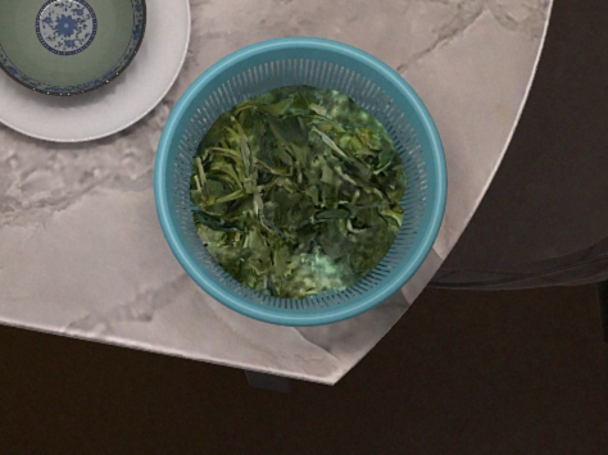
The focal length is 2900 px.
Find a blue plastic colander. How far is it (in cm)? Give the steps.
Location: (193, 268)
Opposite edges: (153, 182), (447, 182)
Span in pixels = 447 - 153 = 294 px
True span ≈ 26.6 cm
Distance from the camera = focal length * true span / span in pixels = 2900 * 26.6 / 294 = 262.4 cm
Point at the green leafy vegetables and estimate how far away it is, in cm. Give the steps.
Location: (308, 230)
Opposite edges: (238, 103), (357, 281)
Span in pixels = sqrt((357 - 238)^2 + (281 - 103)^2) = 214 px
True span ≈ 20.0 cm
Distance from the camera = focal length * true span / span in pixels = 2900 * 20.0 / 214 = 271.0 cm
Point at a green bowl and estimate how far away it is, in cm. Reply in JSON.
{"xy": [45, 42], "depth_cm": 273.0}
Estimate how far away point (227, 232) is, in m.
2.688
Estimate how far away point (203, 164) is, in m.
2.707
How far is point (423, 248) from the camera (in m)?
2.614
